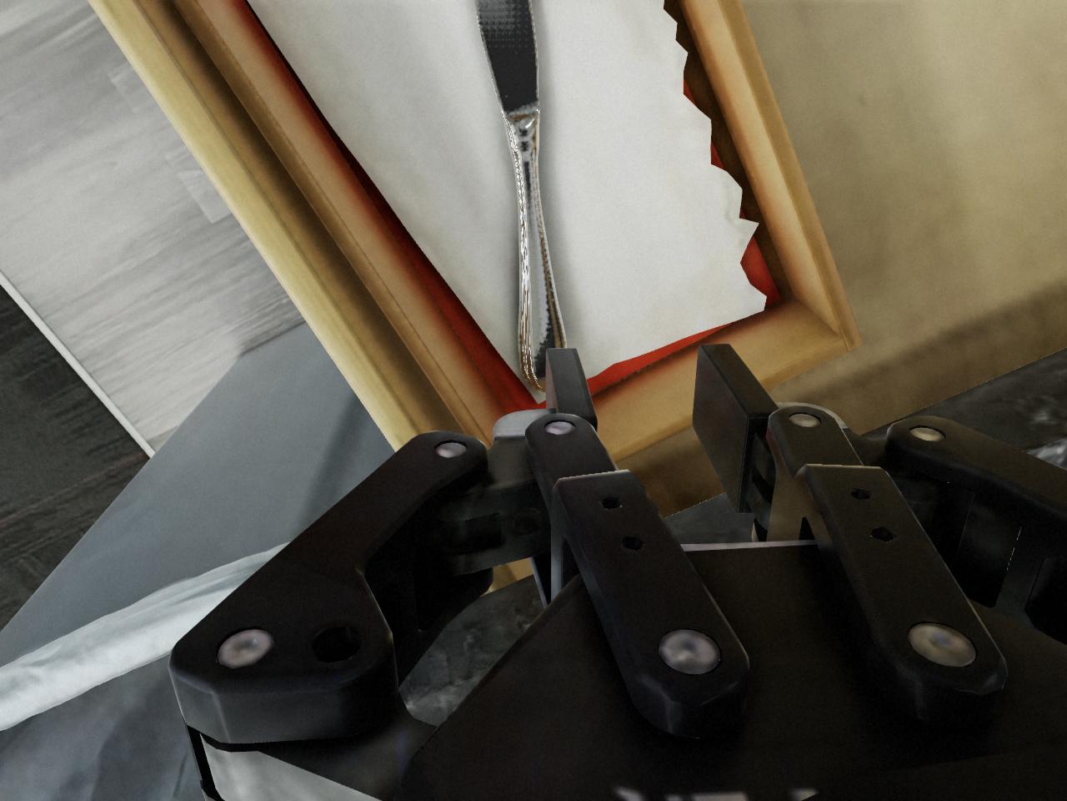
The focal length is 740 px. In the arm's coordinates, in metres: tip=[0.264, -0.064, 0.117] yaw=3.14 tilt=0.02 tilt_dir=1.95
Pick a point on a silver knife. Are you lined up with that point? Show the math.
Silver knife: pixel (504, 37)
Going straight down, the gripper lands at: (570, 225)
Error right in the picture ≈ -0.025 m
Error up in the picture ≈ 0.071 m
Picture right, in the arm's axes = (cos(yaw), sin(yaw)) = (cos(3.14), sin(3.14)) = (-1.000, 0.002)
Picture up, in the arm's axes = (-sin(yaw), cos(yaw)) = (-0.002, -1.000)
Move = error right · picture right + error up · picture up = -0.025 · (-1.000, 0.002) + 0.071 · (-0.002, -1.000) = (0.025, -0.071) m
Target = tip + move = (0.264, -0.064) + (0.025, -0.071) = (0.289, -0.135) m
Distance to move = √(0.025² + (-0.071)²) = 0.075 m
Lined up (within 0.02 m)? 0.075 ≥ 0.02, so no
